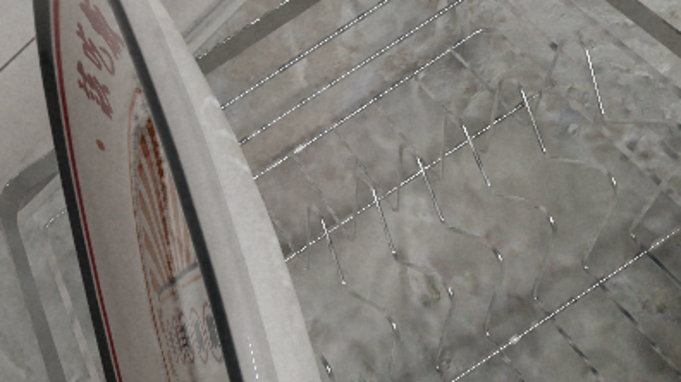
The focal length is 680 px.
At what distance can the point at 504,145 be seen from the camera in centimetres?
41.7

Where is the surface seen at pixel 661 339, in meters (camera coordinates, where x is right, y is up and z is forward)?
(0.162, -0.075, 0.345)

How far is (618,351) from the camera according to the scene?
347mm

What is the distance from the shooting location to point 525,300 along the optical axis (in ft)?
1.215

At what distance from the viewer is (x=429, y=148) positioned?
0.429m

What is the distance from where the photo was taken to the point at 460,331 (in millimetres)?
371

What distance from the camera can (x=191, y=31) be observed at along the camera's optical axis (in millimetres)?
547

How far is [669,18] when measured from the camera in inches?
16.96

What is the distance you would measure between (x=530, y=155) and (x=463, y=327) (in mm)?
113

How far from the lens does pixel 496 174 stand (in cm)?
41.0

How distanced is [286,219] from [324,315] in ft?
0.230

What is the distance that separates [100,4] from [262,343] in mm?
94

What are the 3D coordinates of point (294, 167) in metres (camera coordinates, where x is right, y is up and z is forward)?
(-0.030, 0.015, 0.447)
